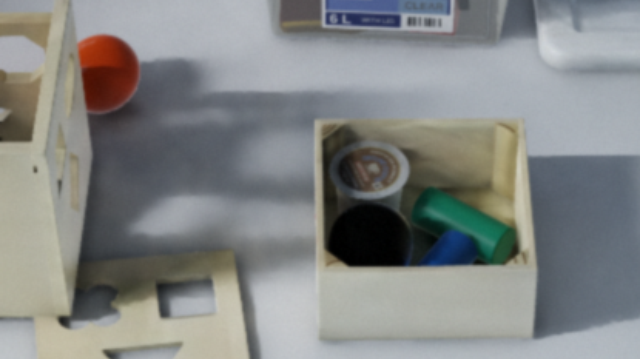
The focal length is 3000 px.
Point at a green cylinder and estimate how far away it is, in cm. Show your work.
Position in the image: (486, 231)
Edges: (415, 201), (511, 251)
Span in the image = √((511 - 415)² + (251 - 201)²) = 108 px
True span ≈ 6.7 cm
Distance from the camera = focal length · true span / span in the image = 3000 · 6.7 / 108 = 186.1 cm
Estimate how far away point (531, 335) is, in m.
1.838
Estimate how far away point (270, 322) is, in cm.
184.7
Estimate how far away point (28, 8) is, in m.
2.045
